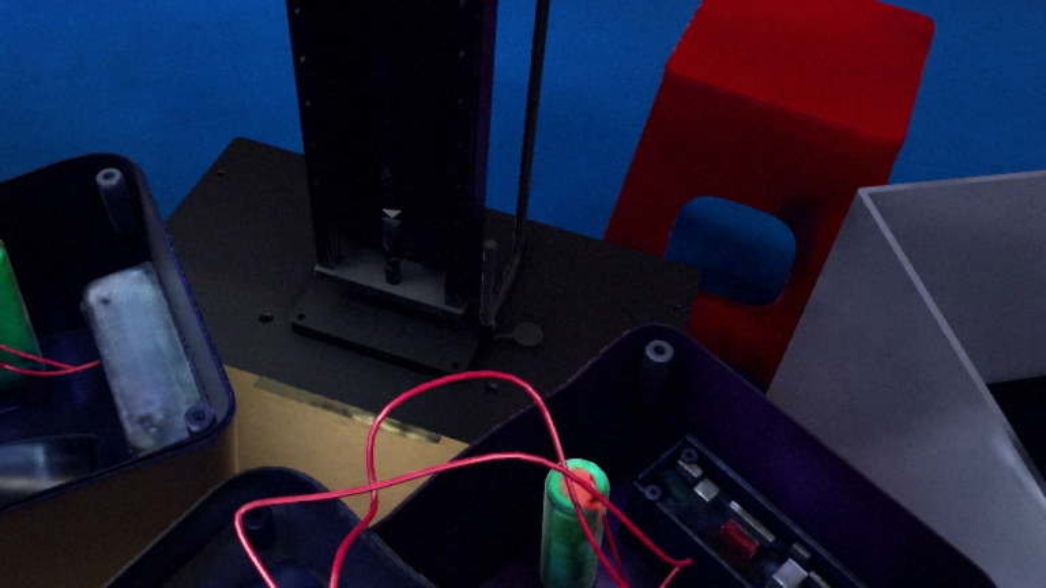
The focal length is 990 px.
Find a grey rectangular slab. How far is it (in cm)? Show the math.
Pixel: (117, 313)
Edge pixels: (105, 371), (182, 345)
Size in the image = √((182 - 105)² + (371 - 345)²) = 81 px
Physical size ≈ 2.8 cm
Distance = focal length × physical size / size in the image = 990 × 2.8 / 81 = 34.2 cm
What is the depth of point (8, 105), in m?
1.64
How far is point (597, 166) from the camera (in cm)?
164.4
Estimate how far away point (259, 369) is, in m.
0.87
